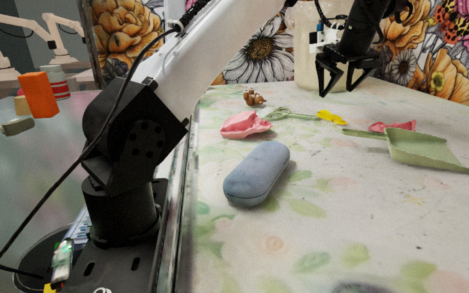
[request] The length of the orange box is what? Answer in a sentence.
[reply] The physical length of the orange box comes to roughly 0.119 meters.
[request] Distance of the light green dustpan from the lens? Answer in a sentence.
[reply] Looking through the camera, the light green dustpan is about 0.527 meters away.
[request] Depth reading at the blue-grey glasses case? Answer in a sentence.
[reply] In camera coordinates, the blue-grey glasses case has a depth of 0.384 meters.
